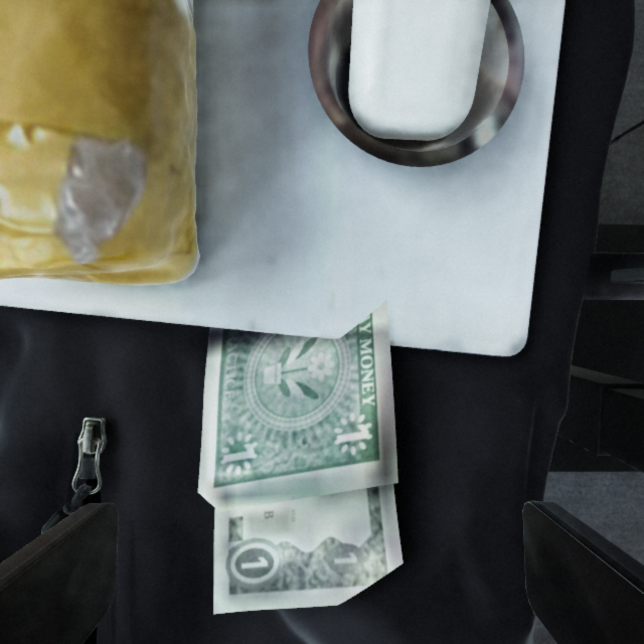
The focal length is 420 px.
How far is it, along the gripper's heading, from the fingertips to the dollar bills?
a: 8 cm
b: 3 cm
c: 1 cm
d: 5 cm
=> d: 5 cm
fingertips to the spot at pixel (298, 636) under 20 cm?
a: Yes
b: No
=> a: Yes
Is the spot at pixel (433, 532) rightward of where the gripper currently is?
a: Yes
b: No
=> a: Yes
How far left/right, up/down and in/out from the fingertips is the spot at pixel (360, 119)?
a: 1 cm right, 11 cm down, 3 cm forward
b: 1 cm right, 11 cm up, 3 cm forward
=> b: 1 cm right, 11 cm up, 3 cm forward
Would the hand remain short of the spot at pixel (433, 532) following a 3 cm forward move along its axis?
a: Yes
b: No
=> a: Yes
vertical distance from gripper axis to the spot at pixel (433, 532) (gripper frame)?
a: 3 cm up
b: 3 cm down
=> b: 3 cm down
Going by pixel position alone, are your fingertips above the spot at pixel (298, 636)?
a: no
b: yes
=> b: yes
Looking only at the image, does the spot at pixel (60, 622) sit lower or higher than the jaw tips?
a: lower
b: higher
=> a: lower
